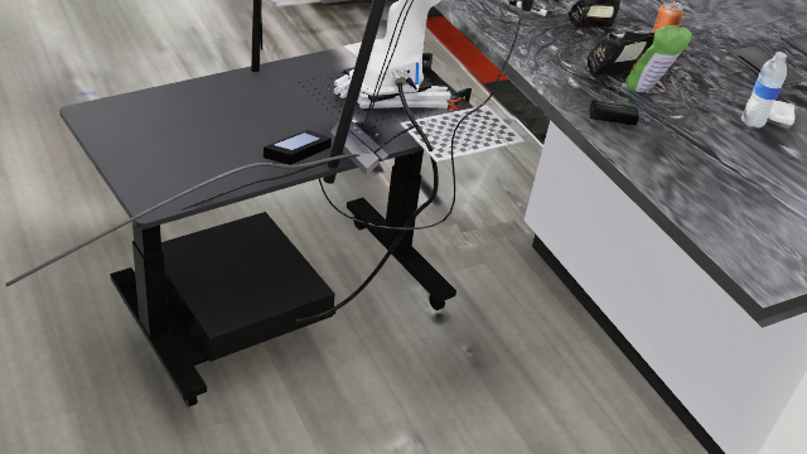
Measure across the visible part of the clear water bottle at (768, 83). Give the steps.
Real span ~ 18.5 cm
Edge pixels: (751, 125), (778, 60)
Span in pixels = sqrt((778 - 751)**2 + (125 - 60)**2) = 70 px
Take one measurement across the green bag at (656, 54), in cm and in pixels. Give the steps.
Real span ~ 20.5 cm
Edge pixels: (630, 89), (679, 27)
Span in pixels = sqrt((679 - 630)**2 + (89 - 27)**2) = 79 px
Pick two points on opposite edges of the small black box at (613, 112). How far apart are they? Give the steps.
Real span ~ 12.9 cm
Edge pixels: (589, 109), (639, 117)
Span in pixels = sqrt((639 - 589)**2 + (117 - 109)**2) = 51 px
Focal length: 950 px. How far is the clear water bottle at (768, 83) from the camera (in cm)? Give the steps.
Depth = focal length * real span / span in pixels = 950 * 18.5 / 70 = 251.1 cm
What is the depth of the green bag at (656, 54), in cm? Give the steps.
Depth = focal length * real span / span in pixels = 950 * 20.5 / 79 = 246.5 cm
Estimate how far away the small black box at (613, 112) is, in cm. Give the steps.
Depth = focal length * real span / span in pixels = 950 * 12.9 / 51 = 240.3 cm
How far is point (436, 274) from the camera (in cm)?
319.3
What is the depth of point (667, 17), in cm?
267.7
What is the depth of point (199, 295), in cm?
284.5
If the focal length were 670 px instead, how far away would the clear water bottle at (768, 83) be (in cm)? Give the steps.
Depth = focal length * real span / span in pixels = 670 * 18.5 / 70 = 177.1 cm
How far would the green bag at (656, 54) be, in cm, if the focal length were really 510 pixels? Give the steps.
Depth = focal length * real span / span in pixels = 510 * 20.5 / 79 = 132.3 cm
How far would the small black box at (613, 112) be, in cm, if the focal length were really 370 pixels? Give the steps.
Depth = focal length * real span / span in pixels = 370 * 12.9 / 51 = 93.6 cm
